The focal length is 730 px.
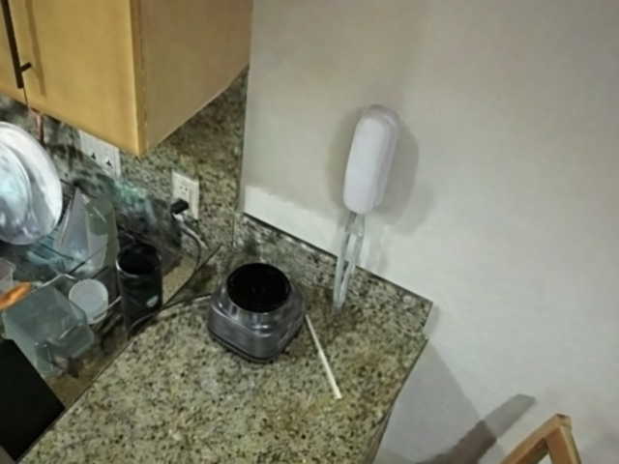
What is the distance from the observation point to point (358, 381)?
1.433 meters

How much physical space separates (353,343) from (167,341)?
0.372 metres

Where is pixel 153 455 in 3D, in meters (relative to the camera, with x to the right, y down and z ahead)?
(-0.271, 0.389, 1.276)

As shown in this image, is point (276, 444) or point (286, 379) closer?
point (276, 444)

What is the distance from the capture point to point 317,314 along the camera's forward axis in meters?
1.539

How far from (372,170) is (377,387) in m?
0.443

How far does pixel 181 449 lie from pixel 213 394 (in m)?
0.122

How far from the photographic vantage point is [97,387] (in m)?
1.358

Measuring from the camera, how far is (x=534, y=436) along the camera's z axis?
1396 millimetres

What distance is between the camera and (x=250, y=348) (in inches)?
55.79

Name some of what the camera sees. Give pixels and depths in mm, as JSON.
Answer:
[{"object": "white thin stick", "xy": [325, 363], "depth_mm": 1447}]

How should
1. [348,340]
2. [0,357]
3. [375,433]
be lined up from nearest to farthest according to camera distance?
[0,357] < [375,433] < [348,340]

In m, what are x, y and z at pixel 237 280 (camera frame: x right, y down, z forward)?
(-0.141, 0.096, 1.439)

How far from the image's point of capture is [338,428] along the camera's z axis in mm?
1355

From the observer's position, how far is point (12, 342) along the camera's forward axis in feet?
4.216

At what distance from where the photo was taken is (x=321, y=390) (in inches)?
55.50

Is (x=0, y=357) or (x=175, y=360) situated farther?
(x=175, y=360)

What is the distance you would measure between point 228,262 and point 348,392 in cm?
40.4
